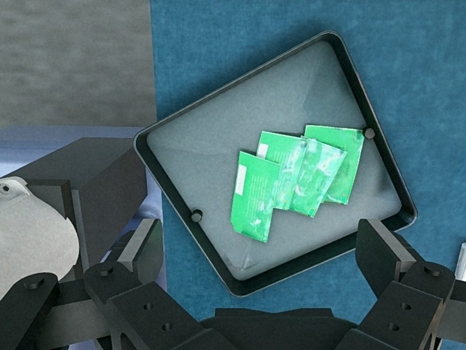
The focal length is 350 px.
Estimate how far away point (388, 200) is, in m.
0.476
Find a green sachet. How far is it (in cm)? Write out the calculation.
Position in the image: (260, 175)
Edge pixels: (234, 193), (274, 200)
Apparent size = sqrt((274 - 234)^2 + (200 - 193)^2) = 41 px
Real size: about 5.5 cm
Depth = focal length * real size / apparent size = 350 * 5.5 / 41 = 47.0 cm
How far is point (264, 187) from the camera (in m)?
0.464
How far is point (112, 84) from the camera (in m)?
1.152
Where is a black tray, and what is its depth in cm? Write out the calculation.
Position in the image: (280, 90)
Edge pixels: (181, 221), (379, 122)
Apparent size = sqrt((379 - 181)^2 + (221 - 122)^2) = 221 px
Real size: about 28.0 cm
Depth = focal length * real size / apparent size = 350 * 28.0 / 221 = 44.3 cm
